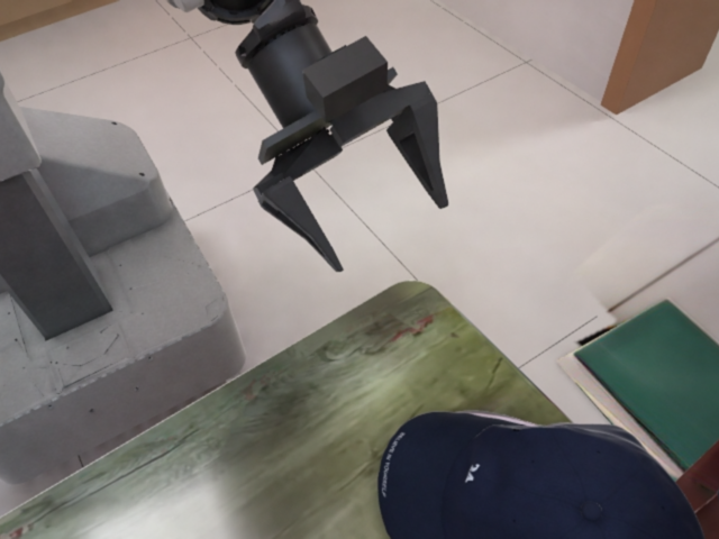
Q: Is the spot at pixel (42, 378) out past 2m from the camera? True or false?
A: false
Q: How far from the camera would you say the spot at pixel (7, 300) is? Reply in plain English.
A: It's 1.127m away.
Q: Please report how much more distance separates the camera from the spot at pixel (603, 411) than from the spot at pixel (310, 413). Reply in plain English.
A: 0.508m farther.
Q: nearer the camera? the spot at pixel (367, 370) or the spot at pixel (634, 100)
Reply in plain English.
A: Pretty sure it's the spot at pixel (367, 370).
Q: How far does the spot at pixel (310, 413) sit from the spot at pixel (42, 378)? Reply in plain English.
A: 0.564m
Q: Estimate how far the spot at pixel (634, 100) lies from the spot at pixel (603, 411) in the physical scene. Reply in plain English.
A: Close to 0.998m.
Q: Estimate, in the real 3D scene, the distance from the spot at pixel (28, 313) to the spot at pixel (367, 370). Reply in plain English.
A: It's about 0.623m.
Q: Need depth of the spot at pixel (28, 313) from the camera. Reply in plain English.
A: I'd estimate 1.017m.
